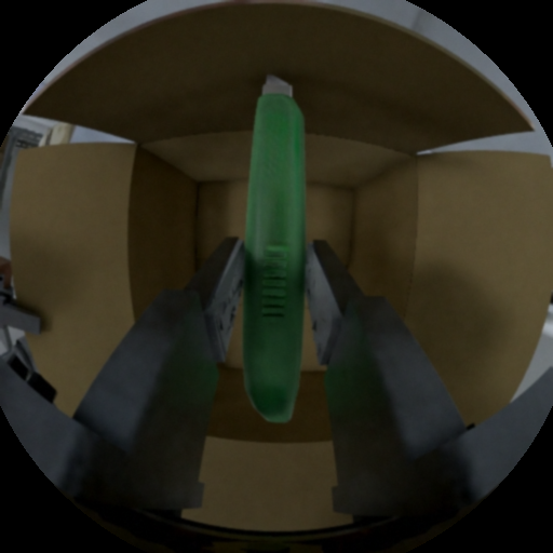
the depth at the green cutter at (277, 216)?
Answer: About 6.2 centimeters
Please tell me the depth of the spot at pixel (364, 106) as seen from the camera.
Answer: About 7.3 centimeters
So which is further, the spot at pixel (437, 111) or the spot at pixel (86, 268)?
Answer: The spot at pixel (86, 268)
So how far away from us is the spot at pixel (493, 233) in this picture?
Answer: About 8.3 centimeters
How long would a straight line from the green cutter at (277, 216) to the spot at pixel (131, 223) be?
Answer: About 14.4 centimeters
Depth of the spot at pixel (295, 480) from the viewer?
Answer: About 14.9 centimeters
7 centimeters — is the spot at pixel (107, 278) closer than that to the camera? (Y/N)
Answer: N
